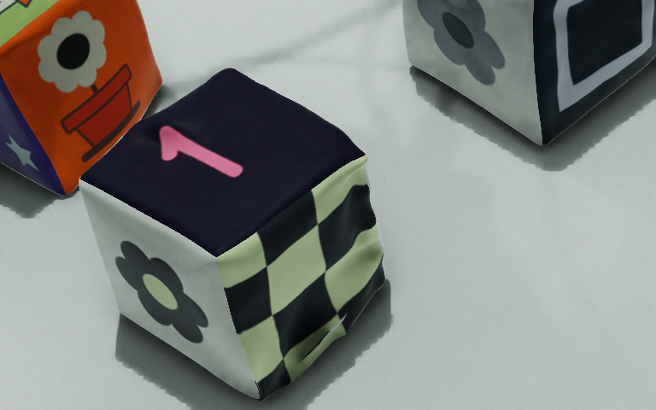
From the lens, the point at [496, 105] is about 0.623 meters away.
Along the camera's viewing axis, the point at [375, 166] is 0.626 meters out.
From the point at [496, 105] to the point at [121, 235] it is 0.178 meters.
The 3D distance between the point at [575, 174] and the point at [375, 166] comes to 0.083 meters.
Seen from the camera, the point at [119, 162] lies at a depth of 0.536 meters.
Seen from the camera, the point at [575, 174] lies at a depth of 0.604 meters.
